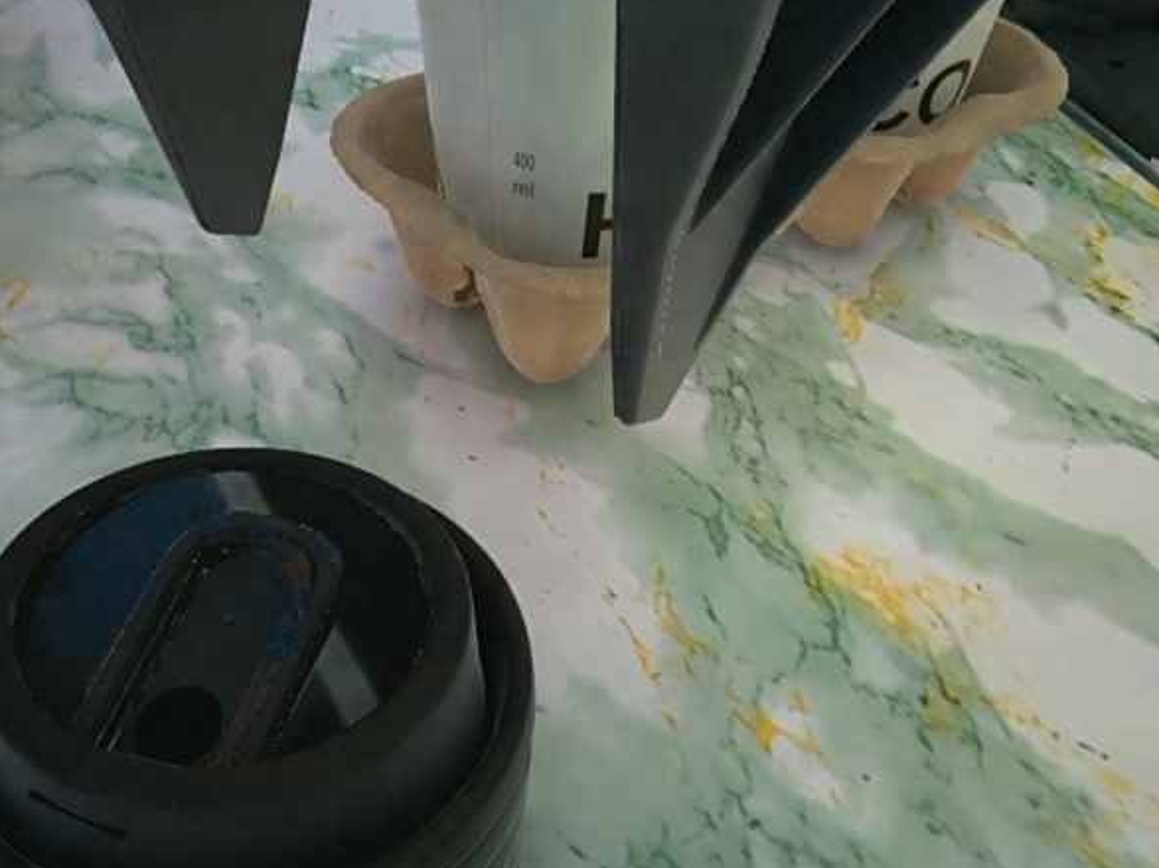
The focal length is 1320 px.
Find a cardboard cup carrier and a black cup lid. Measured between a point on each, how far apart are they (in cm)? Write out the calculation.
Cardboard cup carrier: pixel (389, 141), depth ≈ 33.5 cm
Black cup lid: pixel (322, 691), depth ≈ 18.4 cm
Gap across the image ≈ 12.2 cm
Depth gap = 33.5 − 18.4 = 15.1 cm
Straight-line distance = √(gap across the image² + depth gap²) = √(12.2² + 15.1²) = 19.4 cm
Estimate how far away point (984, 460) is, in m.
0.32
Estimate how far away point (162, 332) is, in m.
0.34
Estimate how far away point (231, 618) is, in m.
0.19
